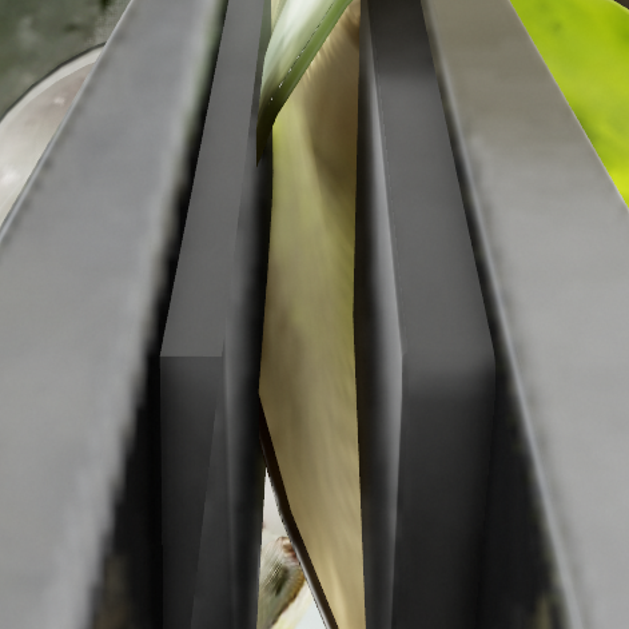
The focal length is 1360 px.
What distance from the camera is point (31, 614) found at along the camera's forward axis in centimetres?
3.2

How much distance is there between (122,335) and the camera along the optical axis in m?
0.043

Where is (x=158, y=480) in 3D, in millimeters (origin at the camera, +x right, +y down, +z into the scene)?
(-5, 6, 47)

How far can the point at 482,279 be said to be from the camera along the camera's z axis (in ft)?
0.158

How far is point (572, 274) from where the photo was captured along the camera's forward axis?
1.84 inches

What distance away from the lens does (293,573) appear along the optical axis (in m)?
0.502

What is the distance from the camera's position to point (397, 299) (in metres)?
0.048

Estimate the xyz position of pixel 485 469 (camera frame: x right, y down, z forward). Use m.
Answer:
(0.006, 0.005, 0.045)

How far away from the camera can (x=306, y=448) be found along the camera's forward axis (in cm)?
8.4

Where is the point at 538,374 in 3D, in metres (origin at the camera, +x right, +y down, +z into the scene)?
(0.007, 0.002, 0.041)

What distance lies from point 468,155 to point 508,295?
1.2 centimetres

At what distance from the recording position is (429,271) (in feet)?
0.160

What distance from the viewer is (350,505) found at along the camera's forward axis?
0.090m
